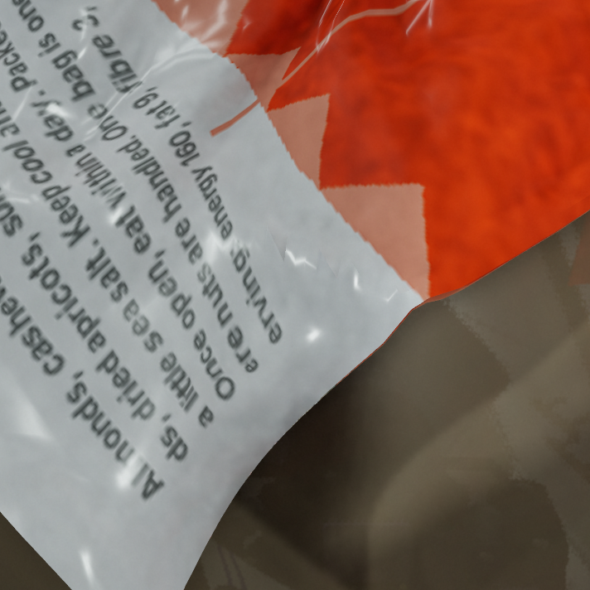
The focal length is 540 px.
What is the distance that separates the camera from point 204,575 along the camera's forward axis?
9.2 centimetres

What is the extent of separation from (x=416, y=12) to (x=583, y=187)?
25 mm

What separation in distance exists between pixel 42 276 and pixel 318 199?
2.7cm

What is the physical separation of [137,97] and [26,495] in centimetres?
4.1

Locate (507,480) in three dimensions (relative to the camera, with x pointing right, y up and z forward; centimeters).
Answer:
(3.7, -3.2, 8.5)

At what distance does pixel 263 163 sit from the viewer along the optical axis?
5.7cm

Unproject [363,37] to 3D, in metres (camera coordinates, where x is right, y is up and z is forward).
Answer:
(0.008, 0.026, 0.060)

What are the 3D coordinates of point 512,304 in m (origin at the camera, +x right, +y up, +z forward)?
(0.035, -0.002, 0.084)

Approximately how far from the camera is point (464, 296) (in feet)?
0.277

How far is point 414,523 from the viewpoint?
0.088m

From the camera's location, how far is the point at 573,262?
0.270 ft

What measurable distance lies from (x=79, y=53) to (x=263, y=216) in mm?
25

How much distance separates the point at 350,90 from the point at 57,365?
40 millimetres

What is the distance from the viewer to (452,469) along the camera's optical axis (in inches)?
3.40

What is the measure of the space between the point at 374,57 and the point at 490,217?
0.068 feet

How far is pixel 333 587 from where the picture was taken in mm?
90

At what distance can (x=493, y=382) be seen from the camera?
85mm

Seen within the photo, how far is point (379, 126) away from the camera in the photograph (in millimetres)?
56
